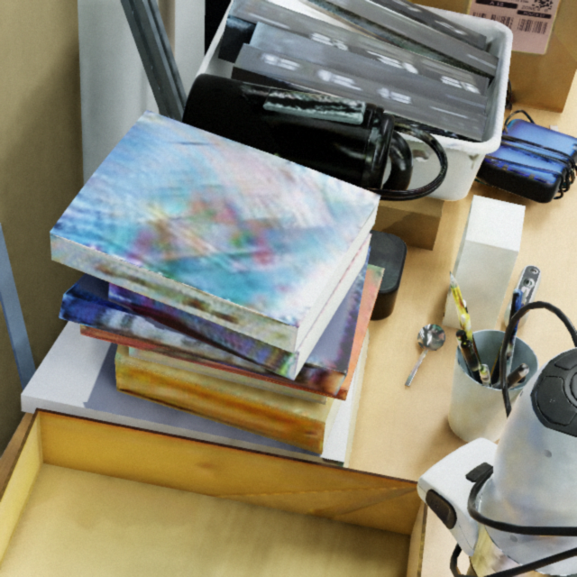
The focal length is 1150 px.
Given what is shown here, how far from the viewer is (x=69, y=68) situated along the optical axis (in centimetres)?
177.2

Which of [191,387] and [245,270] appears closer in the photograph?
[245,270]

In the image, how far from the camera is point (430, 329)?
1.21 metres

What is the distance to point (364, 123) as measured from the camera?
1083mm

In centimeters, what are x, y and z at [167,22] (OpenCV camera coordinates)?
(-23.9, -52.6, 227.8)

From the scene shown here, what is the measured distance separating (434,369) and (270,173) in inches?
11.87

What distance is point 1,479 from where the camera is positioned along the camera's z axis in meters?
1.03

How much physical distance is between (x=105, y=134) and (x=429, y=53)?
105.2 centimetres

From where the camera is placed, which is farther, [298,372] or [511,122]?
[511,122]

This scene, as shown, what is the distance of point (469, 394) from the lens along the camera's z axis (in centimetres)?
106.1

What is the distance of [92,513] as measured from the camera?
1011 millimetres

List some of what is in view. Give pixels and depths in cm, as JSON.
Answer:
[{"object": "book", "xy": [234, 250], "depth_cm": 92.9}, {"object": "dark grey box", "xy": [284, 38], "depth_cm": 123.7}]

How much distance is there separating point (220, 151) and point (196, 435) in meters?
0.25

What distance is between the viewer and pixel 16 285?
1.78 m

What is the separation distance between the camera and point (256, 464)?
39.12 inches

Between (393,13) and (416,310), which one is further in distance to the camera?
(393,13)

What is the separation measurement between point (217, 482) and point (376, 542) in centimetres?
15.0

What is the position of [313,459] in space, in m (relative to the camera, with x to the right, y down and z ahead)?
(0.022, 0.150, 1.016)
